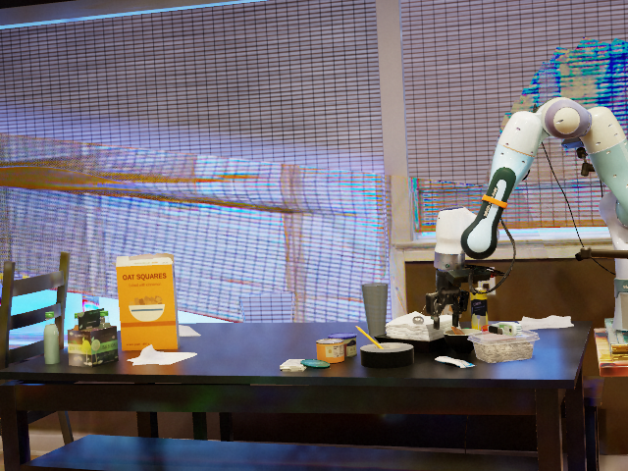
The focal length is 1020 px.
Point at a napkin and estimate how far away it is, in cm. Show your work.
Location: (170, 358)
Edge pixels: (140, 354), (197, 354)
Size in the image = 197 − 140 = 57 px
True size ≈ 18.3 cm
Distance = focal length × true size ÷ size in the image = 1020 × 18.3 ÷ 57 = 327.5 cm
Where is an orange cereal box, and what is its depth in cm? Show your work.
Location: (139, 306)
Edge pixels: (118, 304), (176, 300)
Size in the image = √((176 − 118)² + (304 − 300)²) = 58 px
True size ≈ 19.7 cm
Distance = focal length × true size ÷ size in the image = 1020 × 19.7 ÷ 58 = 346.4 cm
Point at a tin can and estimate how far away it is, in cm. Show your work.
Location: (330, 349)
Edge pixels: (317, 351), (344, 351)
Size in the image = 344 − 317 = 27 px
True size ≈ 8.1 cm
Distance = focal length × true size ÷ size in the image = 1020 × 8.1 ÷ 27 = 306.0 cm
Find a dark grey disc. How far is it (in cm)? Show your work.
Location: (398, 355)
Edge pixels: (360, 355), (413, 355)
Size in the image = 413 − 360 = 53 px
True size ≈ 15.4 cm
Distance = focal length × true size ÷ size in the image = 1020 × 15.4 ÷ 53 = 296.4 cm
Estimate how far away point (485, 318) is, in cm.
343.0
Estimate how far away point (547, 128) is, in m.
2.75
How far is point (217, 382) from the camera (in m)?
2.94
